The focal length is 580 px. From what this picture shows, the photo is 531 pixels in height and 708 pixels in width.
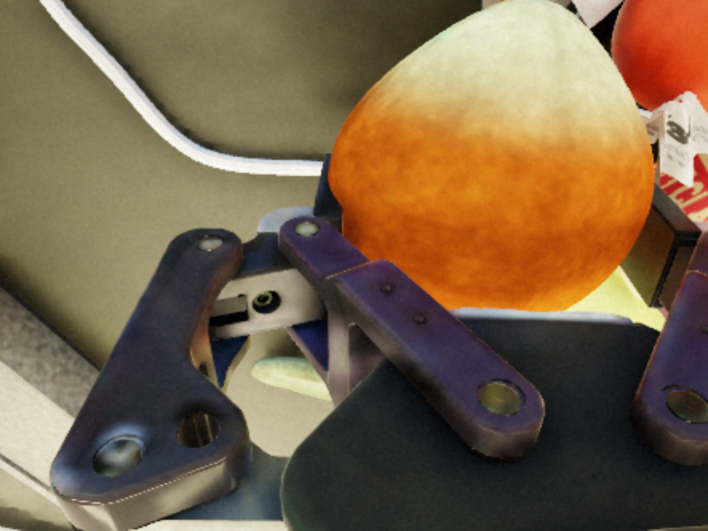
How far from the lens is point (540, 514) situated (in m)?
0.070

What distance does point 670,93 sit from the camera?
0.450 ft

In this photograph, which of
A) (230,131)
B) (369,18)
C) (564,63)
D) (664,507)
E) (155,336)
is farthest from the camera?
(230,131)

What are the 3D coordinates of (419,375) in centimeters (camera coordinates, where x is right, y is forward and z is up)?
(0.9, 8.2, -1.5)

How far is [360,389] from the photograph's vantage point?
8.6 cm

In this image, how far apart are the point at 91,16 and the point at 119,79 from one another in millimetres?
18

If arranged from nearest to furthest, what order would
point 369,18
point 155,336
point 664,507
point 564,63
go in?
point 664,507
point 155,336
point 564,63
point 369,18

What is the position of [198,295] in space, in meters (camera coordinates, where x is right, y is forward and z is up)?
(-0.027, 0.100, -0.005)

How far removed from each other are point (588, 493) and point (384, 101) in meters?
0.086

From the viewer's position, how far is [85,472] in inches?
2.85

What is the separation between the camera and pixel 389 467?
2.95 inches

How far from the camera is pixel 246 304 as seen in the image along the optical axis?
0.118 meters

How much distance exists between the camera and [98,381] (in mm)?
84

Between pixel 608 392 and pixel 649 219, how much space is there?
0.218 ft

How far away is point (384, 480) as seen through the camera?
7.3cm

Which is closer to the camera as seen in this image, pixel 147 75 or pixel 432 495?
pixel 432 495

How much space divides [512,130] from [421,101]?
0.020m

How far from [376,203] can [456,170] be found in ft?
0.062

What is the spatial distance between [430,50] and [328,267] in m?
0.056

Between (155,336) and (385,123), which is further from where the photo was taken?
(385,123)

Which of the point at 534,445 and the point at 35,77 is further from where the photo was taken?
the point at 35,77

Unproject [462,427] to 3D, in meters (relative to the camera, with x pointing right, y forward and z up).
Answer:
(0.014, 0.076, -0.021)

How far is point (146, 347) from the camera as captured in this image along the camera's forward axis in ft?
0.295
